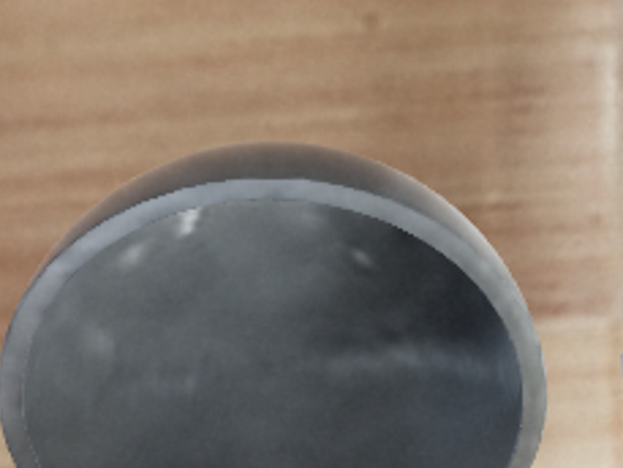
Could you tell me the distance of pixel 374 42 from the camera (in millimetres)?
149

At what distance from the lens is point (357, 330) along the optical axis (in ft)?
0.389

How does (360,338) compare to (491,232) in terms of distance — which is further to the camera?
(491,232)

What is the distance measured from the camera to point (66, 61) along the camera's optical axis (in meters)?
0.151

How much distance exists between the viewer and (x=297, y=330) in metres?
0.120

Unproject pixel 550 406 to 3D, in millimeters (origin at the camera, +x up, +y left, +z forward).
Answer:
(-19, -26, 167)

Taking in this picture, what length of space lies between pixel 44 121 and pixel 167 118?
1.2 centimetres

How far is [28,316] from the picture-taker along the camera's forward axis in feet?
0.328

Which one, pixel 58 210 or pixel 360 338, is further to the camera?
pixel 58 210

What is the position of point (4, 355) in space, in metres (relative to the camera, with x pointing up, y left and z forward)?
(-0.008, 0.020, 0.102)

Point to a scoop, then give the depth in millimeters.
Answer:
(292,406), 121 millimeters

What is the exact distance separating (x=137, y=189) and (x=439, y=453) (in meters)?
0.033

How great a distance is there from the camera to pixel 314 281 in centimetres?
11.8

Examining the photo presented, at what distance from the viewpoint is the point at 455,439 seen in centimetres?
11.4

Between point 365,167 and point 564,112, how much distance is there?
0.192ft

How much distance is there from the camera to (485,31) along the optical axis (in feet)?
0.488

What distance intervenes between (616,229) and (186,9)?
4.9 cm
